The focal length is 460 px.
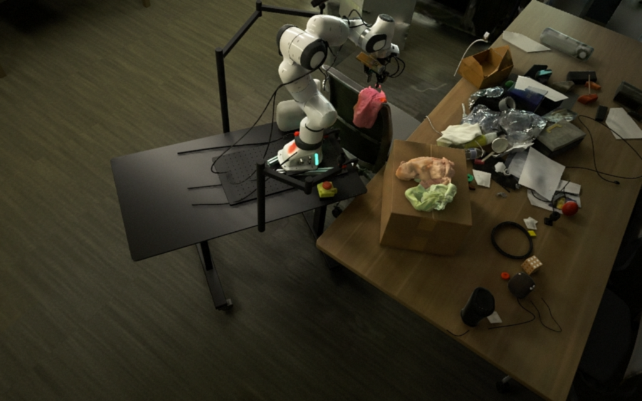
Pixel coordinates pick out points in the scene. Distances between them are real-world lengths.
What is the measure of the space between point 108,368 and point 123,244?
757 millimetres

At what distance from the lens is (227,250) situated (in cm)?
286.9

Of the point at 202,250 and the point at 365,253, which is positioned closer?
the point at 365,253

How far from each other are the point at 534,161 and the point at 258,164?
5.338 feet

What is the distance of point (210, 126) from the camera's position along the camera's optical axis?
3527 mm

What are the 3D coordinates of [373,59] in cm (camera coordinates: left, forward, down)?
(-23.7, 205.3, -63.4)

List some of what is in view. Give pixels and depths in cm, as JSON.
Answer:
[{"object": "white cloth", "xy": [458, 137], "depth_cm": 256.6}, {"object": "white sheet", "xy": [548, 171], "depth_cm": 252.0}, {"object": "open cardboard box", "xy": [478, 68], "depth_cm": 287.5}, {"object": "speaker", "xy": [480, 297], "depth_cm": 185.5}]

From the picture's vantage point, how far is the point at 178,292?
267.2cm

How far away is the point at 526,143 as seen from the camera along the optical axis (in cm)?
257.7

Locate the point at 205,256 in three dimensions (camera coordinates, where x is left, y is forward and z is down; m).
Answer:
(0.639, 2.543, 0.312)

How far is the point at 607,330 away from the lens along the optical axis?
7.242ft

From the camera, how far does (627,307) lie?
2.299m

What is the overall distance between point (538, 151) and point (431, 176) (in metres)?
0.991

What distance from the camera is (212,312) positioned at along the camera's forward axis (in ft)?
8.582

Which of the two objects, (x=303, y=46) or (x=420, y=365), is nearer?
(x=303, y=46)

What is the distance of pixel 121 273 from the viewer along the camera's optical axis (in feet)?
8.899

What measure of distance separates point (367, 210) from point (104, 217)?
1.752 metres

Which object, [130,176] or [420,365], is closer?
[130,176]
